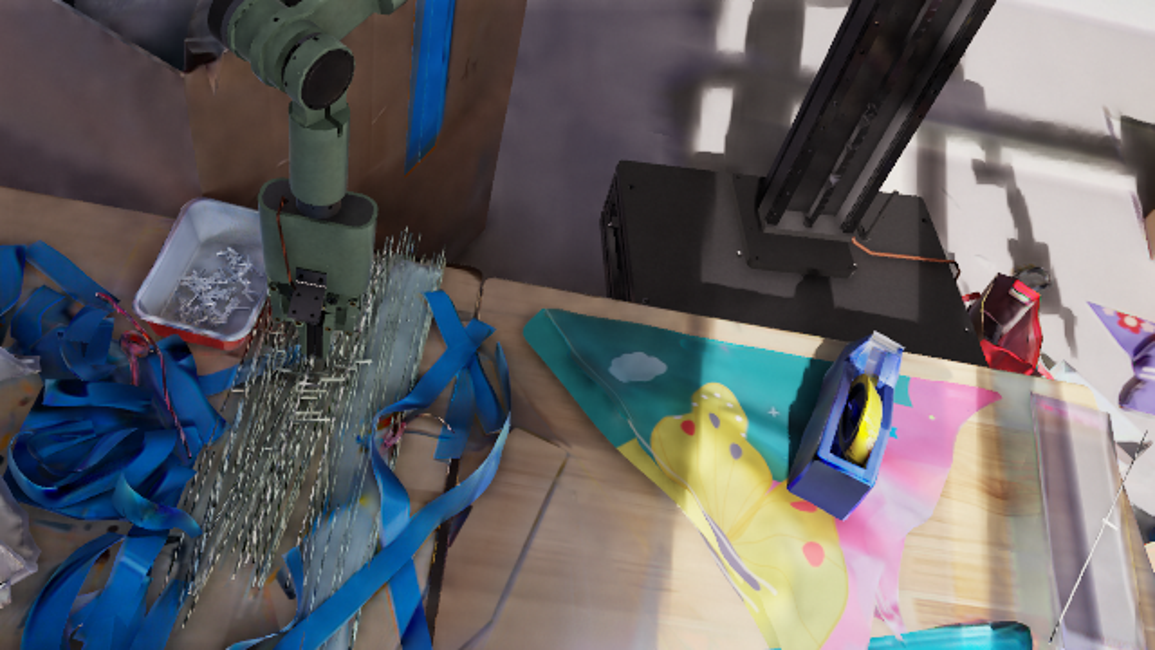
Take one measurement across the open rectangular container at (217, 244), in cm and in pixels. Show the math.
Physical size ≈ 12.3 cm
Edge pixels: (161, 247), (263, 303)
Size in the image = √((263 - 161)² + (303 - 247)²) = 116 px
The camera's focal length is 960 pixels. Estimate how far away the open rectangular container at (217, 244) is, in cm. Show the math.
Distance = focal length · physical size / size in the image = 960 · 12.3 / 116 = 101.8 cm
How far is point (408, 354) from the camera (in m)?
1.01
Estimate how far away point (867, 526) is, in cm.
99.4
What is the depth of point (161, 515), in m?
0.82
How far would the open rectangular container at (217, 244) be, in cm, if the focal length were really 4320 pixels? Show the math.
Distance = focal length · physical size / size in the image = 4320 · 12.3 / 116 = 458.1 cm
